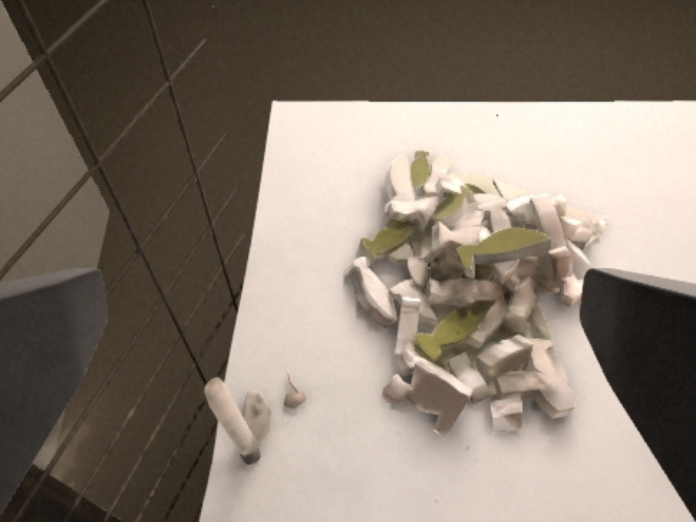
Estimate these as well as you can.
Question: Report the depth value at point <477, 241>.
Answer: The distance between the lens and point <477, 241> is 437 millimeters.

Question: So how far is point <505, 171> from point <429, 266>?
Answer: Point <505, 171> and point <429, 266> sit about 119 millimeters from each other.

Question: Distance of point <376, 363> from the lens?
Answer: From where the picture was taken, point <376, 363> is about 416 millimeters away.

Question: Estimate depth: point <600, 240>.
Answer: In camera coordinates, point <600, 240> has a depth of 475 millimeters.

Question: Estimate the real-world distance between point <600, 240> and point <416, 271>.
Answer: The estimated distance from point <416, 271> to point <600, 240> is 152 millimeters.

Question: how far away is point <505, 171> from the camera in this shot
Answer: Relative to the camera, point <505, 171> sits at a depth of 513 millimeters.

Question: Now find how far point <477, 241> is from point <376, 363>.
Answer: The Euclidean distance from point <376, 363> to point <477, 241> measures 113 millimeters.

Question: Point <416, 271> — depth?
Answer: Point <416, 271> lies at roughly 443 millimeters from the camera.

